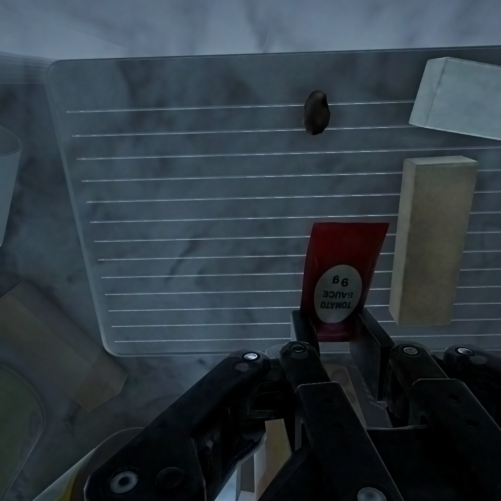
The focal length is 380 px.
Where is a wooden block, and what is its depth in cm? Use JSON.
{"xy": [432, 189], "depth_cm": 15.4}
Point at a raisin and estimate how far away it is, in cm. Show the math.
Position in the image: (314, 121)
Edges: (304, 111), (331, 113)
Size in pixels = √((331 - 304)² + (113 - 111)²) = 27 px
Actual size ≈ 1.1 cm
Depth = focal length × actual size / size in pixels = 380 × 1.1 / 27 = 15.5 cm
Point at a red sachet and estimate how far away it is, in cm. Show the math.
Position in the image: (337, 293)
Edges: (304, 267), (370, 287)
Size in pixels = √((370 - 304)² + (287 - 267)²) = 69 px
Actual size ≈ 2.8 cm
Depth = focal length × actual size / size in pixels = 380 × 2.8 / 69 = 15.4 cm
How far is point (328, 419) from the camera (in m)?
0.084
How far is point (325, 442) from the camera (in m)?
0.077
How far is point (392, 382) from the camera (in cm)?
12.3
